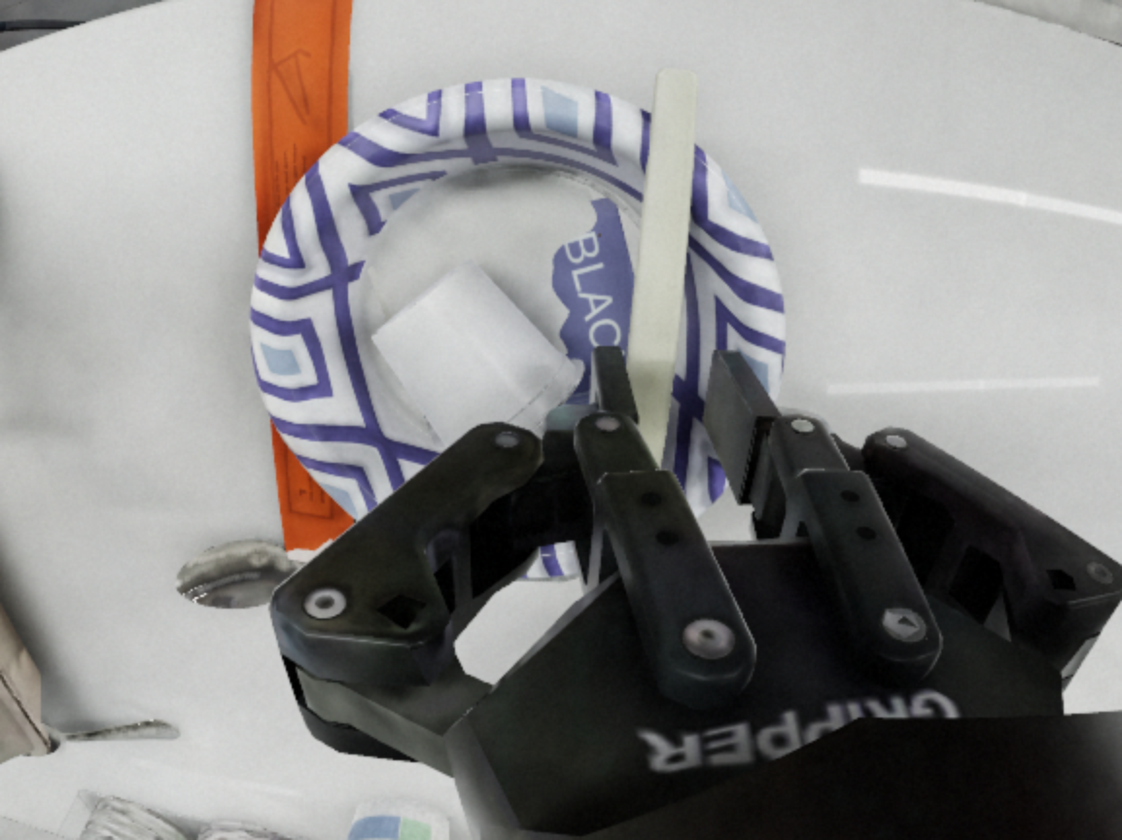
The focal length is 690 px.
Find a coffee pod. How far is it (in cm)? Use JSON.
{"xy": [430, 341], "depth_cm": 17.6}
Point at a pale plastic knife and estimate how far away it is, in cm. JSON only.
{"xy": [654, 395], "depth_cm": 18.8}
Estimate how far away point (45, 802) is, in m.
0.420
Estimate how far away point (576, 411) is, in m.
0.139
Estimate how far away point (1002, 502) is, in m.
0.099
